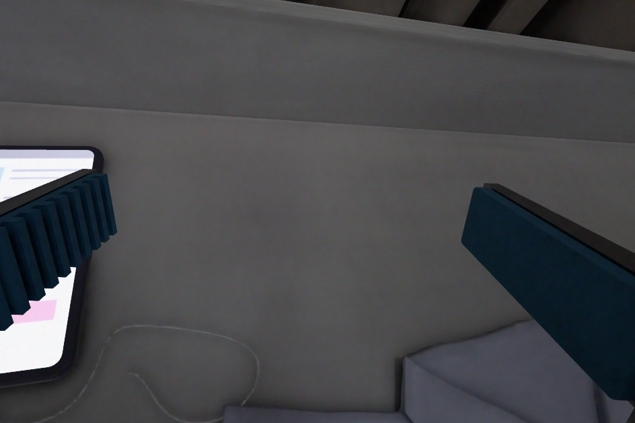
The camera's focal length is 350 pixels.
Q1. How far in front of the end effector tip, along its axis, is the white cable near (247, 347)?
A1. 7.2 cm.

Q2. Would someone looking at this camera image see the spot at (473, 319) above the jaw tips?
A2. No.

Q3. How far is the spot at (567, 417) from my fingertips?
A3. 23.3 cm.

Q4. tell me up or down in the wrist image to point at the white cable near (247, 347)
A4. Down.

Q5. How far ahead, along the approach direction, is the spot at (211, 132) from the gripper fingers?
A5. 20.9 cm.

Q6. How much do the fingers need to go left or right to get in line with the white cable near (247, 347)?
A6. Left 2.6 cm.

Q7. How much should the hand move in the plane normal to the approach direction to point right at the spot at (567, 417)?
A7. Right 16.2 cm, then down 15.5 cm.

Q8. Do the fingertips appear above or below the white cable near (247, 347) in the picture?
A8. Above.

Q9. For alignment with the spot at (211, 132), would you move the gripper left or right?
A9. Left.

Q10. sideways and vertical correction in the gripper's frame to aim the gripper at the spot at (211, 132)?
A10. Left 7.0 cm, then down 1.4 cm.

